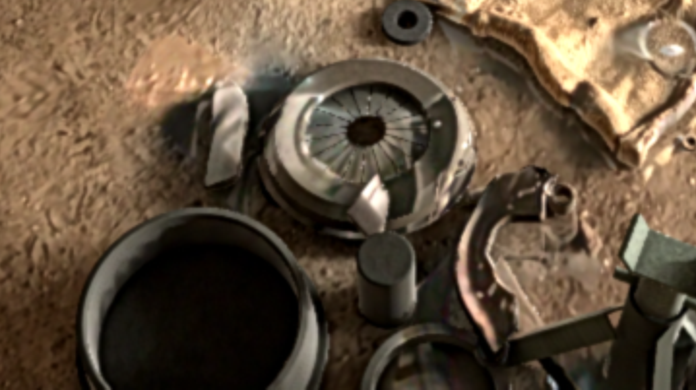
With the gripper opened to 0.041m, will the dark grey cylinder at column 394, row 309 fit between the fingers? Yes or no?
no

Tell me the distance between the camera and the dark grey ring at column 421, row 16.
1.63m

